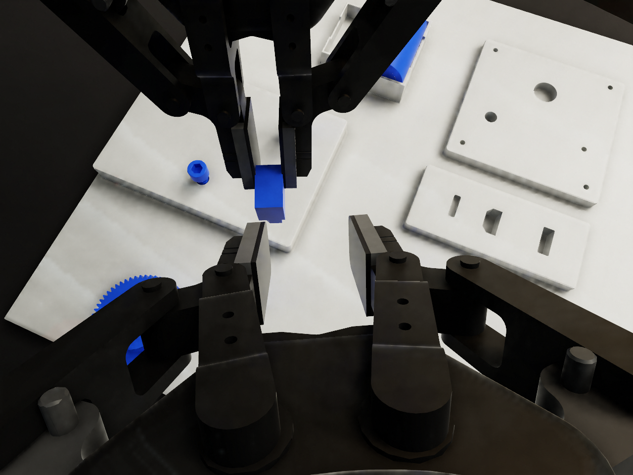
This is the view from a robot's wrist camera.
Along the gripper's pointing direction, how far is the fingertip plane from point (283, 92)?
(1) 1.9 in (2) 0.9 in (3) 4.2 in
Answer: 2
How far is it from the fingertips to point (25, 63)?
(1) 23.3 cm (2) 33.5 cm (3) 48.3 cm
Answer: 2
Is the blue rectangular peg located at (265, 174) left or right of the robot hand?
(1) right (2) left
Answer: 2
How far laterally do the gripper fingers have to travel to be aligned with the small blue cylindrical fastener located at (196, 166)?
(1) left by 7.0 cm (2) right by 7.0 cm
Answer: 1
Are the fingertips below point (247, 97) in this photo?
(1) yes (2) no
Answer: 1
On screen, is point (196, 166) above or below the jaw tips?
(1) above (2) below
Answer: 1
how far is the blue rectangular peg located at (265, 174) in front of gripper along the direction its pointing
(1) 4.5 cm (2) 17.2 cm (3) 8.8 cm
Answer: 1
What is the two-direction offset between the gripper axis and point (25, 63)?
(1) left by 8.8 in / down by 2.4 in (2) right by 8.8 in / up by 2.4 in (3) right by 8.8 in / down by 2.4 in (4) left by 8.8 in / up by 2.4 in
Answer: 4
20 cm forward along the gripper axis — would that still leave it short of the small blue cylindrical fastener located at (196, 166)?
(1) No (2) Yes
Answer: 1
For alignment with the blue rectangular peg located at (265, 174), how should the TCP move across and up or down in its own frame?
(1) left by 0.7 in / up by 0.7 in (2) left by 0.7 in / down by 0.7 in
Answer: 1
